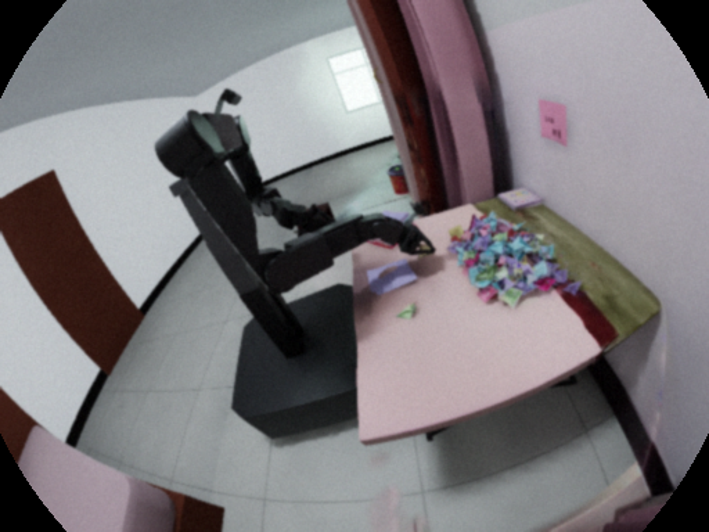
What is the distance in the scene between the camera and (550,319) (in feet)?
1.647

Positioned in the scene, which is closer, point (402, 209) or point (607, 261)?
point (607, 261)

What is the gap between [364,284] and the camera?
2.793 feet

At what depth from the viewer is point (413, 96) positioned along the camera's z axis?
1064 mm

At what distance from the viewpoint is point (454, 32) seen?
685mm

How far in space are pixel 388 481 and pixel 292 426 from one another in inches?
16.36

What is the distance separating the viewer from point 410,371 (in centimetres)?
54.6

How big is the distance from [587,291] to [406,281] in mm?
524

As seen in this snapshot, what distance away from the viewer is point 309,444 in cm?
92.6

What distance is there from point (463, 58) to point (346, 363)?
121.5 centimetres

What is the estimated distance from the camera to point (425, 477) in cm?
69.3

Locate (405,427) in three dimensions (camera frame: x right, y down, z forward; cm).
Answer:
(9.6, 30.6, 44.3)

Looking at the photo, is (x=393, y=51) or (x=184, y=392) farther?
(x=184, y=392)

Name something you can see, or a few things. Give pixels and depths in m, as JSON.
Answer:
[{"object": "pink table cloth", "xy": [421, 392], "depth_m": 0.495}, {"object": "lilac square paper sheet", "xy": [392, 279], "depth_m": 0.823}, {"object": "pink curtain", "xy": [475, 119], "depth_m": 0.886}]

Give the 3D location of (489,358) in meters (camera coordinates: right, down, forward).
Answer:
(0.285, 0.194, 0.498)

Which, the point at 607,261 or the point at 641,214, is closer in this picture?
the point at 641,214

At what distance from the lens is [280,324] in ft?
3.028

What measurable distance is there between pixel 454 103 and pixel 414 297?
30.32 inches
